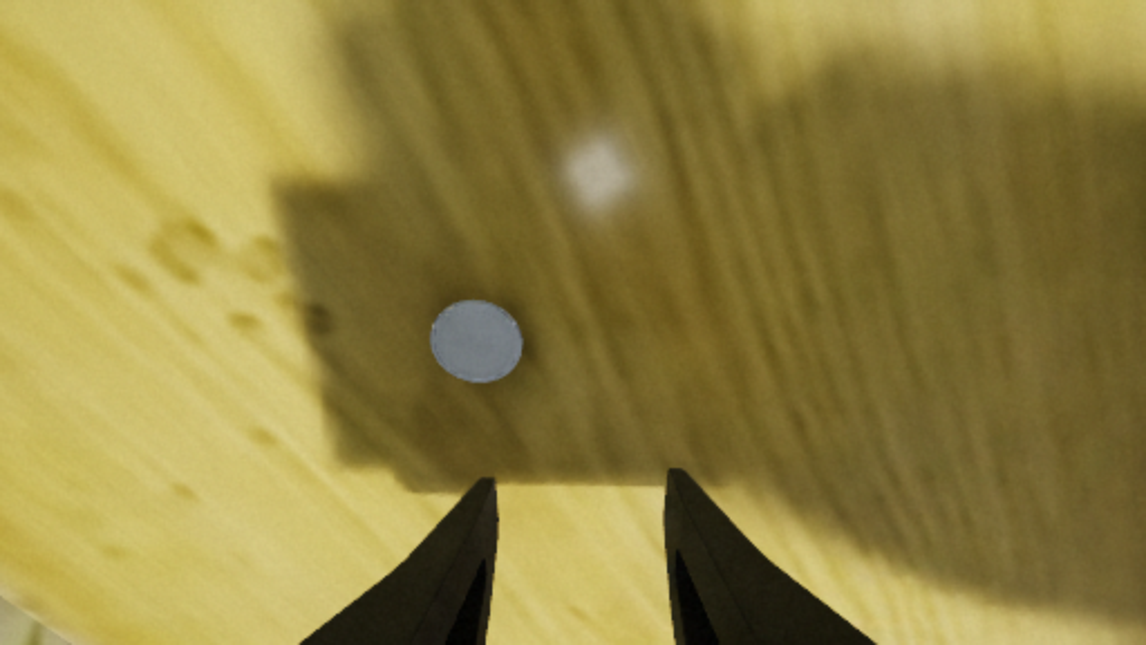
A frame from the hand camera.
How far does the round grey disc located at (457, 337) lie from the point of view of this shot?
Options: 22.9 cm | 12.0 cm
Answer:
12.0 cm
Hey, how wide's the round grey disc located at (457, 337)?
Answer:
2.0 cm
